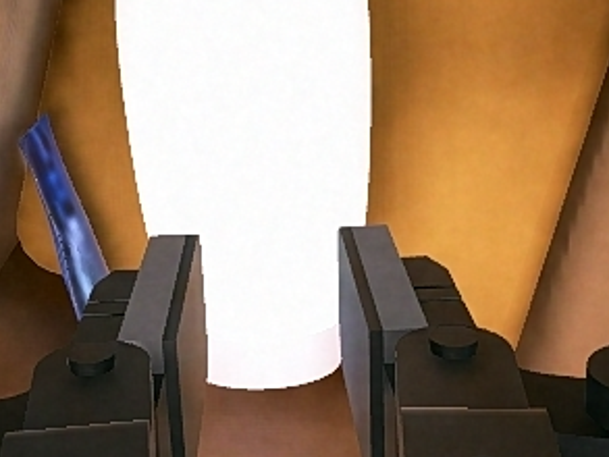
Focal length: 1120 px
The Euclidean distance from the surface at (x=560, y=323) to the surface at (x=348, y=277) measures 13 cm.
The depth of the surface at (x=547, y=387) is 12 cm.
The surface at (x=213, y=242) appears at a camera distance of 22 cm.
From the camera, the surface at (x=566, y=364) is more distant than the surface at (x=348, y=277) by 11 cm.
